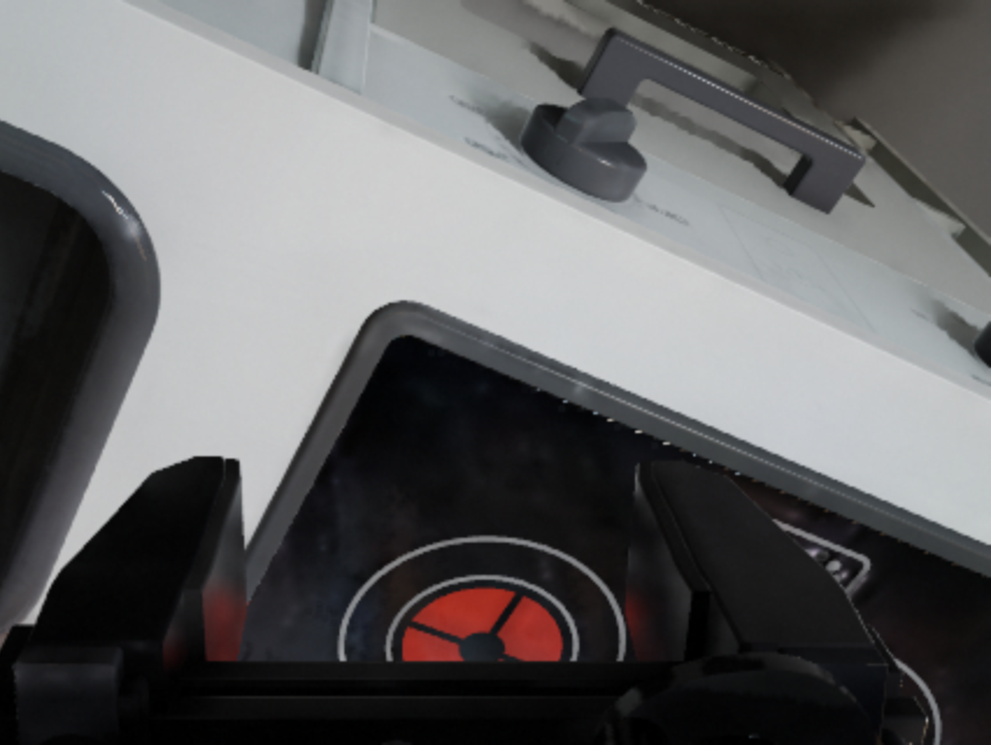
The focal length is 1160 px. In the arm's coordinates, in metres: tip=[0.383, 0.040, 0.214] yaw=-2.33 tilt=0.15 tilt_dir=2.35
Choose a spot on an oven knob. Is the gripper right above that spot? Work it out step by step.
Oven knob: pixel (605, 166)
Spot straight below the gripper: (419, 160)
Error right in the picture ≈ 0.055 m
Error up in the picture ≈ -0.018 m
Picture right, in the arm's axes = (cos(yaw), sin(yaw)) = (cos(-2.33), sin(-2.33)) = (-0.688, -0.725)
Picture up, in the arm's axes = (-sin(yaw), cos(yaw)) = (0.725, -0.688)
Move = error right · picture right + error up · picture up = 0.055 · (-0.688, -0.725) + (-0.018) · (0.725, -0.688) = (-0.051, -0.027) m
Target = tip + move = (0.383, 0.040) + (-0.051, -0.027) = (0.332, 0.013) m
Length of the move = √((-0.051)² + (-0.027)²) = 0.058 m
Lined up (within 0.02 m)? 0.058 ≥ 0.02, so no
